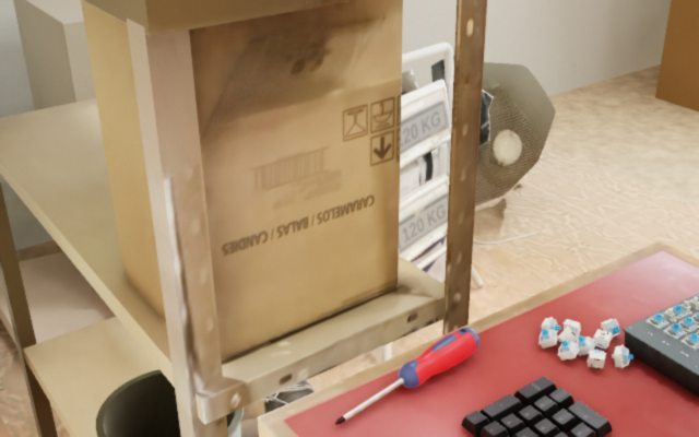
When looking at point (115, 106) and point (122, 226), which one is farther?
point (122, 226)

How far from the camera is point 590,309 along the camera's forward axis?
84.2 cm

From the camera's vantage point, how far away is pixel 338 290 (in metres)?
0.93

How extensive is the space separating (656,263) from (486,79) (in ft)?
5.28

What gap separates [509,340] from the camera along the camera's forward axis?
2.618 feet

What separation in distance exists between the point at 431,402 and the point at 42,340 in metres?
1.62

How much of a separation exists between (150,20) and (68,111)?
3.130 ft

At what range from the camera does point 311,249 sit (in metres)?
0.88

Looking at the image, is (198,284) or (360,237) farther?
(360,237)

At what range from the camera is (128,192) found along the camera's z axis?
906 millimetres

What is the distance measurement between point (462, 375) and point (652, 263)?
300mm

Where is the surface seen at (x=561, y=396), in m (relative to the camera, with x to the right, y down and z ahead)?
(0.180, 0.150, 0.711)

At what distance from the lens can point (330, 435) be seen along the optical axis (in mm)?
685

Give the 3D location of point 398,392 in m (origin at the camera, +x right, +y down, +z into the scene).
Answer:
(0.042, 0.152, 0.732)

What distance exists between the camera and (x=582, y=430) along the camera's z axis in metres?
0.67

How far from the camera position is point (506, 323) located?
0.82m

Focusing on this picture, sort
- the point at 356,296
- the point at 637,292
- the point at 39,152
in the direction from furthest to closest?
the point at 39,152
the point at 356,296
the point at 637,292
